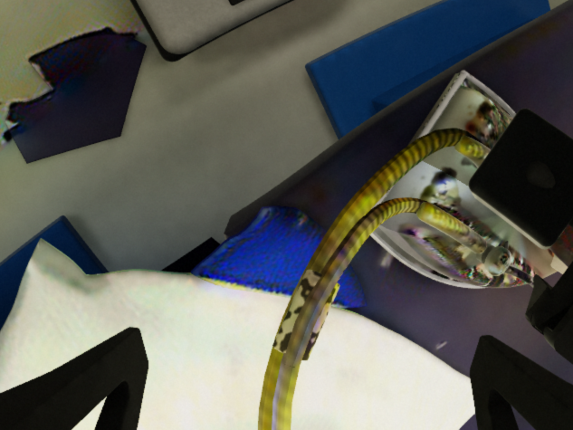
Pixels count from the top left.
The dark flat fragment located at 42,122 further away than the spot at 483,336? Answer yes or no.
Yes.

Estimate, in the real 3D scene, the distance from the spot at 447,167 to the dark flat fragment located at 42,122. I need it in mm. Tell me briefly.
It's about 898 mm.

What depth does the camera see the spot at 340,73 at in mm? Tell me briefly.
I'd say 1009 mm.

